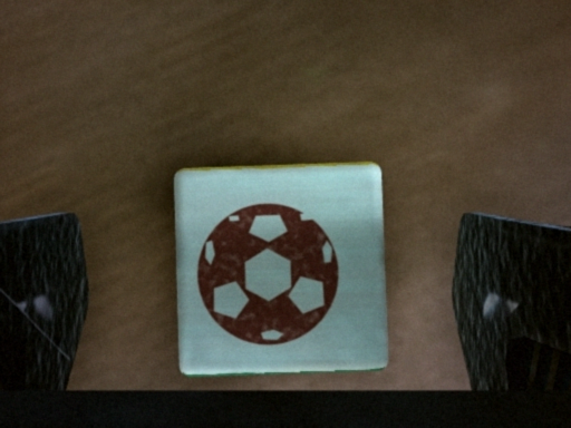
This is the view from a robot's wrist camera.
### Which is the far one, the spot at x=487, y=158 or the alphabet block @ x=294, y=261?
The spot at x=487, y=158.

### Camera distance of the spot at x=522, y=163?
12.5 centimetres.

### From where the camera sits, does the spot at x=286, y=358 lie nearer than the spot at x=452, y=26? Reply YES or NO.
YES.

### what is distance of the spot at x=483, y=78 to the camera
12.5 centimetres.

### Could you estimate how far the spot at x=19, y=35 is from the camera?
12.7 centimetres.

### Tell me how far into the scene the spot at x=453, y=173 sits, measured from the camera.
12.5 centimetres.

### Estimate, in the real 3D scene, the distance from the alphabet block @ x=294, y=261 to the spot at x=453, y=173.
4.5 centimetres.

